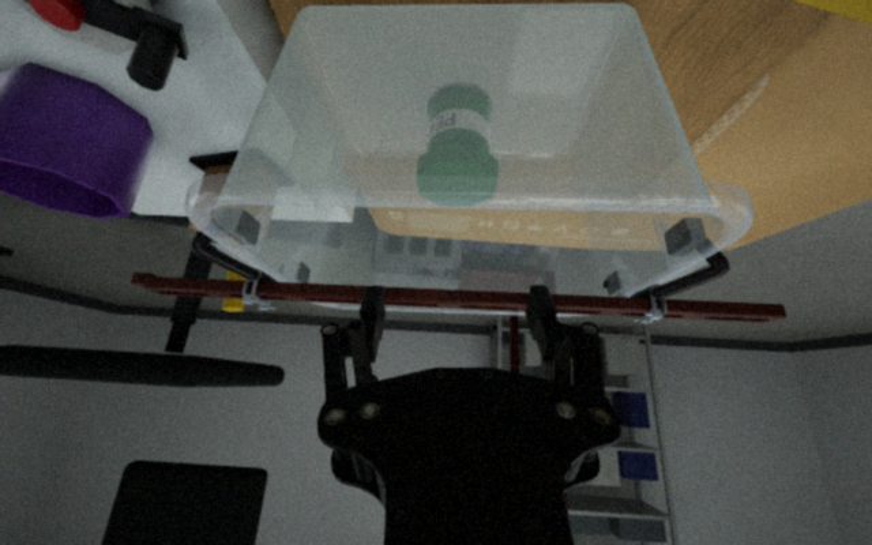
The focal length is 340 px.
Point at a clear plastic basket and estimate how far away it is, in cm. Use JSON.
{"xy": [337, 142], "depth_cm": 16.1}
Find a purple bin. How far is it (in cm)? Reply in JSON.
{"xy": [86, 175], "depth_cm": 24.6}
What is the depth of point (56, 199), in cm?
28.9
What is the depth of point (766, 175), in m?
0.358
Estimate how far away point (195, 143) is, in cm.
31.5
